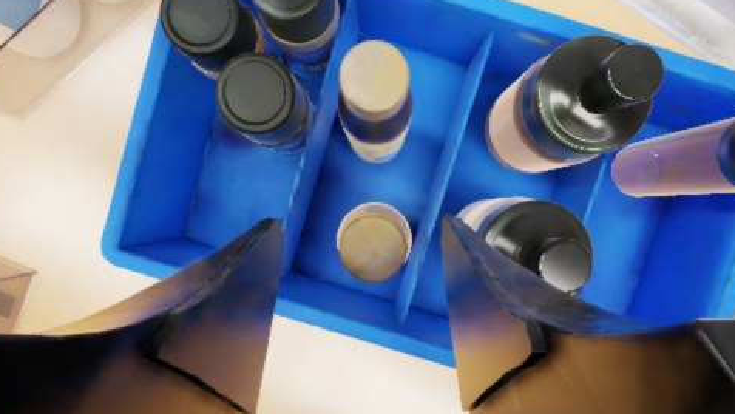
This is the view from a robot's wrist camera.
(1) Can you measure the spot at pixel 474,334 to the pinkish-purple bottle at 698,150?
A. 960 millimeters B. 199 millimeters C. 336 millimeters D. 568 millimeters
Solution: B
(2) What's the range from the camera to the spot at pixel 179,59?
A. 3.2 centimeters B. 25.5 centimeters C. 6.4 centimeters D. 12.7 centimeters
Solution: B
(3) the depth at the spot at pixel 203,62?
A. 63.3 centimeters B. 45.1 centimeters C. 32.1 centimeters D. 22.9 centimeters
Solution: D
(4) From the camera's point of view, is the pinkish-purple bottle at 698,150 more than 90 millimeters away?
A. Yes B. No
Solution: A
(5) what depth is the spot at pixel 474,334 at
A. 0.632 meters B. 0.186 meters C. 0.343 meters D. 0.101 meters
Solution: D
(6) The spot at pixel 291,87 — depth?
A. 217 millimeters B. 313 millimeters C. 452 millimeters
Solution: A
